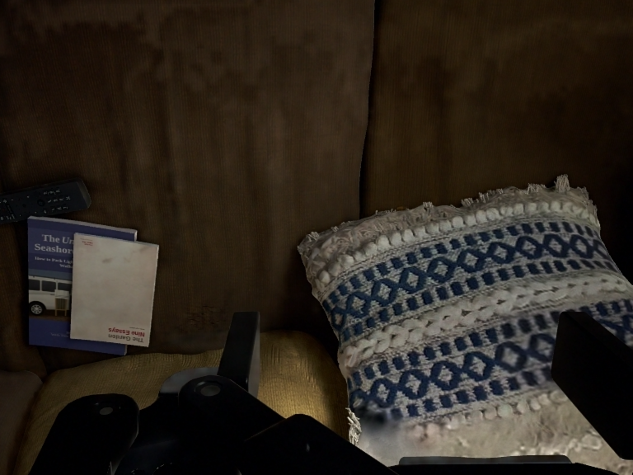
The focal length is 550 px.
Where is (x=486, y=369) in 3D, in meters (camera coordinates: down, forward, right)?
(0.168, 0.694, 0.216)

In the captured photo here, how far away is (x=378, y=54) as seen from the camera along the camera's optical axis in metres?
0.785

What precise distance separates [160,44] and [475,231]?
1.653ft

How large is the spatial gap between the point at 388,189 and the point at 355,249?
0.122 meters

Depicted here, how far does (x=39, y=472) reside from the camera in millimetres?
83

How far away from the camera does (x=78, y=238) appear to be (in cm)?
82.1

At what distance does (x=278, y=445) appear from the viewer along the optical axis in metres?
0.085

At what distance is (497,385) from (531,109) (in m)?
0.414

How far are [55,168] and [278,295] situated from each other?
38.7 cm

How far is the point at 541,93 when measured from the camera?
0.813 metres

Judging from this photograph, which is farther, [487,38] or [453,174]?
[453,174]

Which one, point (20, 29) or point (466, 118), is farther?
point (466, 118)

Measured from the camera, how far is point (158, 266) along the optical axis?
0.866 meters

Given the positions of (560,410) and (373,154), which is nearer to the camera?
(560,410)

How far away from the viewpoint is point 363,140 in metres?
0.826

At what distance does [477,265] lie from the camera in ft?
2.462

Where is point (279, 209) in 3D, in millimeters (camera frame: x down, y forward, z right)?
(-44, 838, -56)
